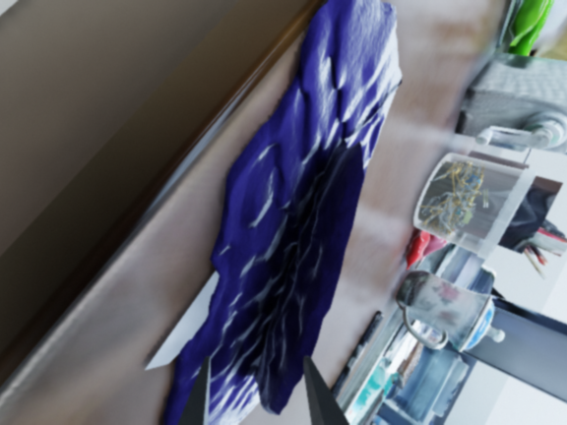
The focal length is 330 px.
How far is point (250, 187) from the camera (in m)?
0.125
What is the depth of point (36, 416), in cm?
10.2
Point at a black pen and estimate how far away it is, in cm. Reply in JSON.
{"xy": [359, 351], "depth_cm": 42.5}
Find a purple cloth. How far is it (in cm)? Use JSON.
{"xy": [268, 283], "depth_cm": 16.3}
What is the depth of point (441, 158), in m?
0.355
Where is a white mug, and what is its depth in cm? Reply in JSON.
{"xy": [427, 305], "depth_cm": 45.5}
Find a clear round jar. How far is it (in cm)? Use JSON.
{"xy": [472, 211], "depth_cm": 31.7}
